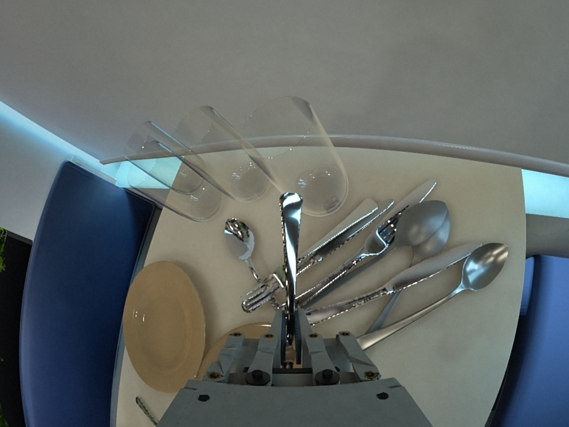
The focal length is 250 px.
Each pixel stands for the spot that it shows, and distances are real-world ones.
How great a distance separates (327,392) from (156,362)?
0.398 metres

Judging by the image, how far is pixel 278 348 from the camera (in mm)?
125

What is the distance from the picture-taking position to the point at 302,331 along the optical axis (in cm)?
14.6

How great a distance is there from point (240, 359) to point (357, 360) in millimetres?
66

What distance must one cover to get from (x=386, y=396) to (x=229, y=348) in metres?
0.083

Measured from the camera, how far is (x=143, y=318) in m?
0.381

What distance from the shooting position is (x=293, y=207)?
0.189 meters

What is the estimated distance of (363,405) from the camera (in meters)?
0.061

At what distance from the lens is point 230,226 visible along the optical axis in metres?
0.358

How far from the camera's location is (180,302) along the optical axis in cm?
35.4

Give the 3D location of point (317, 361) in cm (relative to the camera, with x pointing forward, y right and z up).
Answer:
(10.1, 1.5, -6.8)

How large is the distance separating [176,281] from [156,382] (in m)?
0.182

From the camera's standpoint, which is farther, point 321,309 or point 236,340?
point 321,309

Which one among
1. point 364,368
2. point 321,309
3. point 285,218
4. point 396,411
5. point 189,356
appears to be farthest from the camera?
point 189,356

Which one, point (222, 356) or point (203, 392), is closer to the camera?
point (203, 392)

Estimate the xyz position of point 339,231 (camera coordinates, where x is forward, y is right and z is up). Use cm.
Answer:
(27.7, 6.2, -2.0)

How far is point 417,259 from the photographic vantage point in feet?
0.793
